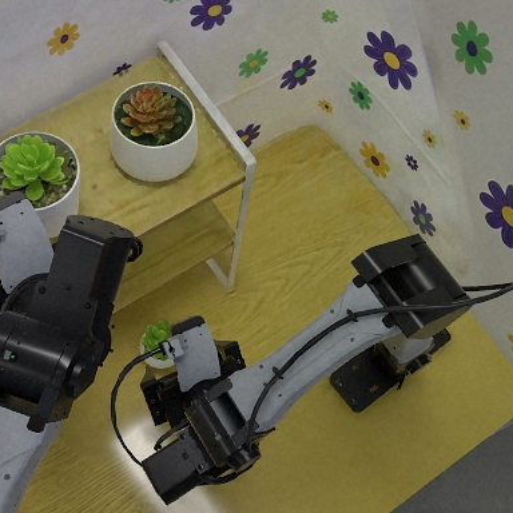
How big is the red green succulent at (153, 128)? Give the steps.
Physical size ≈ 11.1 cm
Edge pixels: (153, 81), (153, 181)
Apparent size = 181 − 81 = 100 px
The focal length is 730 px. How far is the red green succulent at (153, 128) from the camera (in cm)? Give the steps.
Distance = focal length × physical size / apparent size = 730 × 11.1 / 100 = 81.0 cm
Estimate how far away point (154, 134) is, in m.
0.79
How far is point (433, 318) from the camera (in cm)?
67.9
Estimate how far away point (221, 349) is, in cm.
93.4
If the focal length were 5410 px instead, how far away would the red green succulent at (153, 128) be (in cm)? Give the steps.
Distance = focal length × physical size / apparent size = 5410 × 11.1 / 100 = 600.5 cm
